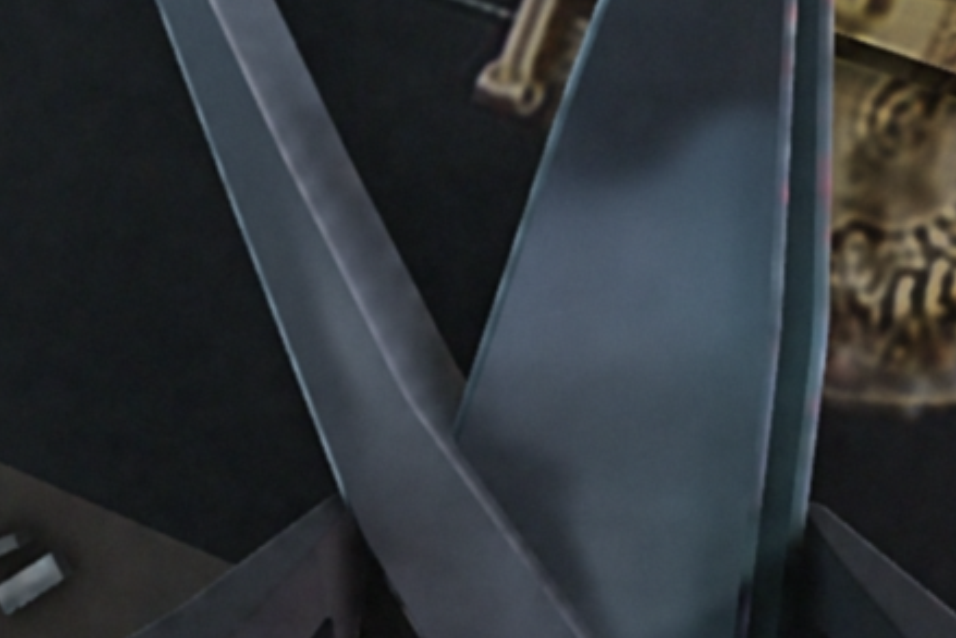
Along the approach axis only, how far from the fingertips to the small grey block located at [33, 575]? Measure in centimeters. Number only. 12.2
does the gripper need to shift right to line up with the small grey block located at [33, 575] no
